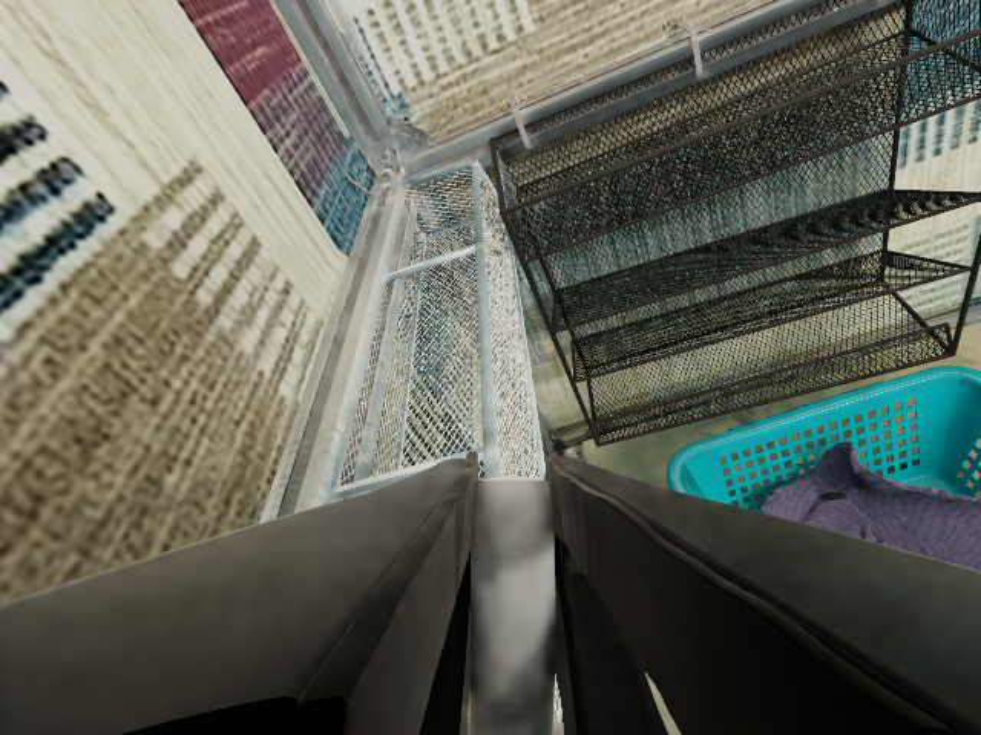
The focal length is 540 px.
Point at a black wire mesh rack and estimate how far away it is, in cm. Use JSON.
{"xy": [900, 259], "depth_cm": 49.0}
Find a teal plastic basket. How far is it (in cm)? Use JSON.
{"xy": [951, 444], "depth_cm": 46.3}
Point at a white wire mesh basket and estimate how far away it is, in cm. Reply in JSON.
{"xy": [489, 398], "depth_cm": 21.1}
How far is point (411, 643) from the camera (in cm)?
2.5
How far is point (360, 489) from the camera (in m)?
0.20
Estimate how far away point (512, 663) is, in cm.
6.7
